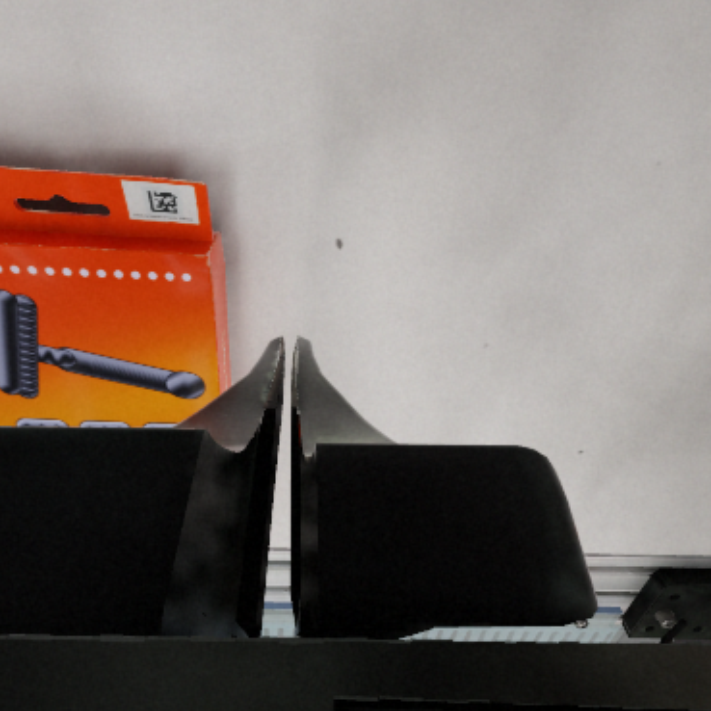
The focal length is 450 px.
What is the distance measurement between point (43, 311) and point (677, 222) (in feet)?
0.80

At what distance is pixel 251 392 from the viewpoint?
100 mm

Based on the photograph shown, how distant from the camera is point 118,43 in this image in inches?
4.95

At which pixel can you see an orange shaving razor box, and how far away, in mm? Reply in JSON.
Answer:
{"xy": [62, 340], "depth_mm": 164}

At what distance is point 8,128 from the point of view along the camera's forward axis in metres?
0.14

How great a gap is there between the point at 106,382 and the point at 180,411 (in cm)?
3.1

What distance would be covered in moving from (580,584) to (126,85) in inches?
6.79

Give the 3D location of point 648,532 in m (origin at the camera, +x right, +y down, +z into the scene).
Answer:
(0.177, 0.101, 0.312)

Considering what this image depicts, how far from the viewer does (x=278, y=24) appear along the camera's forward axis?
0.13 meters

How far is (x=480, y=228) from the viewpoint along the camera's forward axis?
6.93 inches

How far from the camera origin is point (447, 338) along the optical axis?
0.21m

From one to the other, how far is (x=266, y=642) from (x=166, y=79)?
0.534ft

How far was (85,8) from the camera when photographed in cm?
11.9

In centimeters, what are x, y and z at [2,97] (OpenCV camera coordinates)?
(-12.0, -8.9, 13.2)

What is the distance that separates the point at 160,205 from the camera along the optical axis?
0.464 ft
